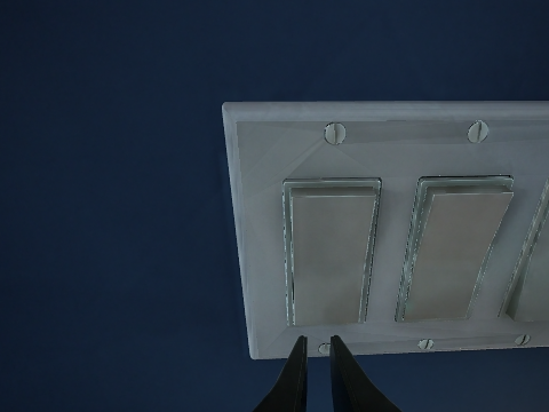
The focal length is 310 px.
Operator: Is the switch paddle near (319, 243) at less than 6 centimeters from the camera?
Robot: no
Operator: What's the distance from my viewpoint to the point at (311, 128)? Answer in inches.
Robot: 3.7 inches
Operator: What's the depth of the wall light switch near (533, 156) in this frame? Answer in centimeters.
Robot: 9.5 centimeters
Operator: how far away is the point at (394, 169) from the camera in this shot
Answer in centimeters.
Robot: 10.0 centimeters
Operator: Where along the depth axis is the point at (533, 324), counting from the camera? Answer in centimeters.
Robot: 12.8 centimeters
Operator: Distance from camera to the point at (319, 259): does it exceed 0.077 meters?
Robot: yes
